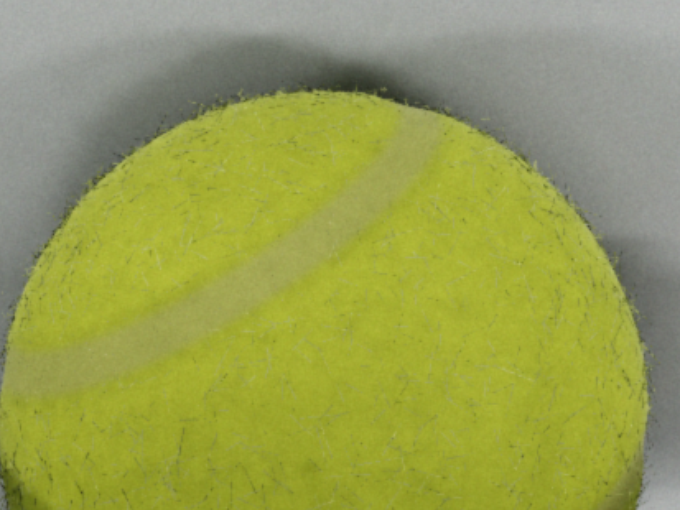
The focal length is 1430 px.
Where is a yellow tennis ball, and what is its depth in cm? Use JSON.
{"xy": [224, 418], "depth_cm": 12.0}
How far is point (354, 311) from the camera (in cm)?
12.1
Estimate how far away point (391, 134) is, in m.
0.14
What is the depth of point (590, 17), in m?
0.17
